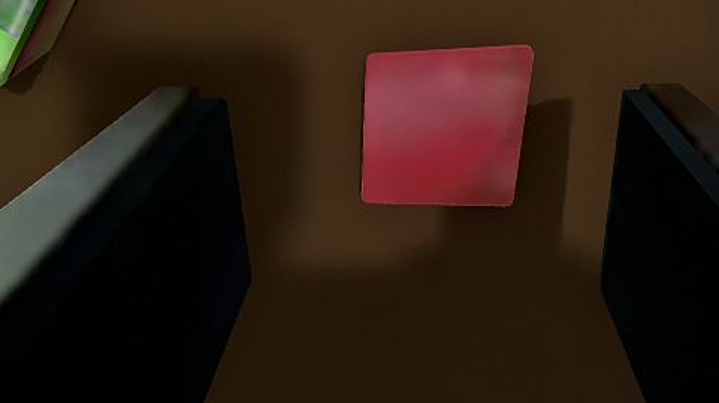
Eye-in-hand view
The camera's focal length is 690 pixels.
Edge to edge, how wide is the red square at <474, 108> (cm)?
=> 2.2 cm
